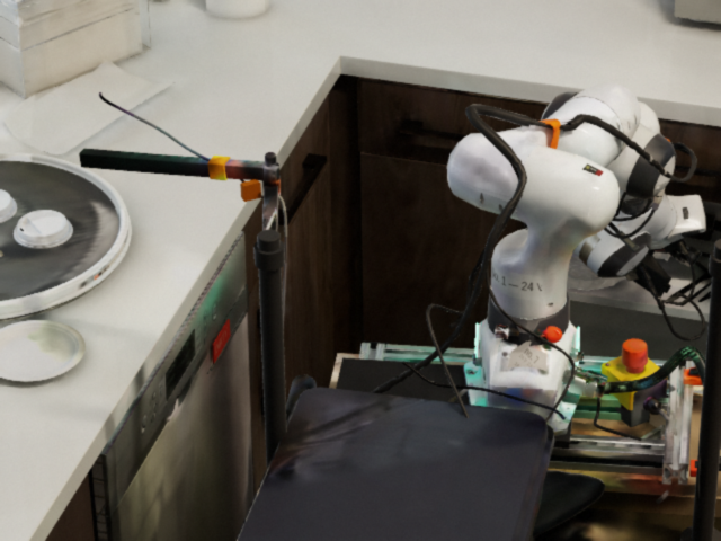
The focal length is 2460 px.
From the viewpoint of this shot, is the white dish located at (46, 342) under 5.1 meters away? Yes
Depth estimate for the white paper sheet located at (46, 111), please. 4.18 meters
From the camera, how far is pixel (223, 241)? 3.85 meters
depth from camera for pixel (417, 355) 3.74 meters
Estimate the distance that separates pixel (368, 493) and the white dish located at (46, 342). 0.62 meters
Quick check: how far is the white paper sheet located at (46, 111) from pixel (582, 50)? 0.95 meters
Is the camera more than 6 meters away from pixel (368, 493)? No
